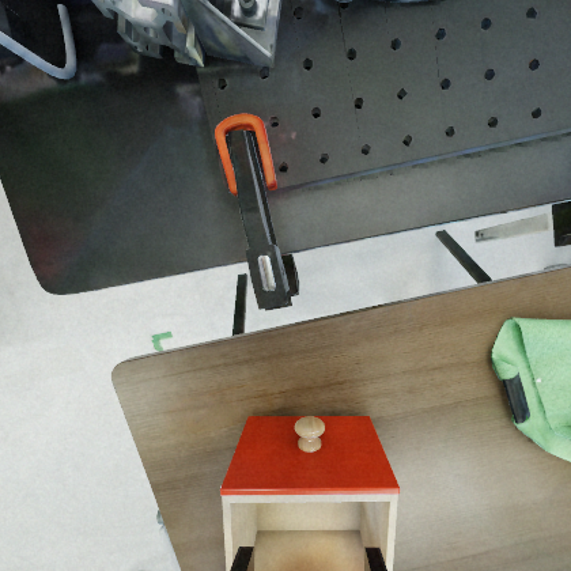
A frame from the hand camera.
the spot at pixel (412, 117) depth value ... 17.6 cm
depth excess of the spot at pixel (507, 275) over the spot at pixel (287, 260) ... 65.8 cm
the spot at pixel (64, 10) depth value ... 20.1 cm
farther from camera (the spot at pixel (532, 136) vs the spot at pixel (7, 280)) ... the spot at pixel (7, 280)
